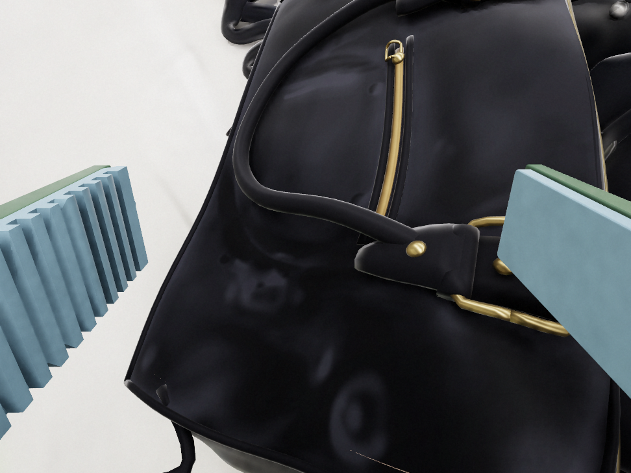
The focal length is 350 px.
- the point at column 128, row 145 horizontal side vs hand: left
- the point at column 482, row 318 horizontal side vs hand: right
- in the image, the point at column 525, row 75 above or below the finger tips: above
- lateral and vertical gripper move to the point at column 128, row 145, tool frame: 20.5 cm left and 5.0 cm down
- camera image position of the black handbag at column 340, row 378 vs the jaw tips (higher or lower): lower
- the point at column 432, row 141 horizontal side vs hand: right
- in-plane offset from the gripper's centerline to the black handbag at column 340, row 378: 0.6 cm right and 7.5 cm down
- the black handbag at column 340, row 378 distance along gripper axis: 2.1 cm
